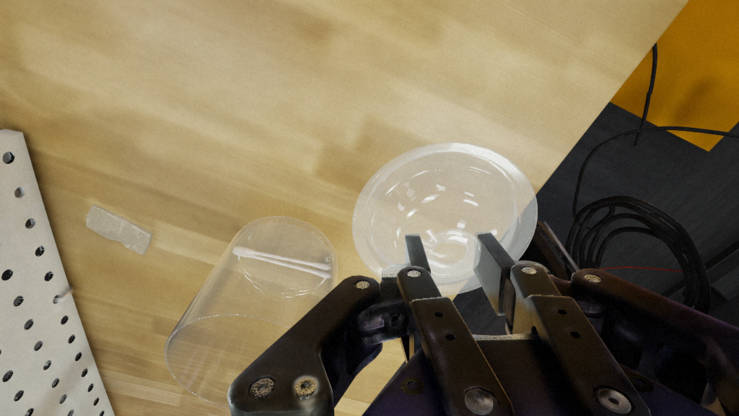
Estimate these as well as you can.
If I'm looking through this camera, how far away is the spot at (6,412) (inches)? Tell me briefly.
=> The range from the camera to the spot at (6,412) is 9.8in.
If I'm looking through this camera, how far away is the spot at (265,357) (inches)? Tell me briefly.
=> The range from the camera to the spot at (265,357) is 3.3in.
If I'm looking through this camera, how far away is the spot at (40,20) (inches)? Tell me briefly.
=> The range from the camera to the spot at (40,20) is 7.3in.
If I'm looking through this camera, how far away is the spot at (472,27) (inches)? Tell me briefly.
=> The range from the camera to the spot at (472,27) is 7.3in.
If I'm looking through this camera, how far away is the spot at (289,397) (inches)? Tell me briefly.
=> The range from the camera to the spot at (289,397) is 2.9in.
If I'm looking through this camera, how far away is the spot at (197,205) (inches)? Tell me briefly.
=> The range from the camera to the spot at (197,205) is 9.7in.
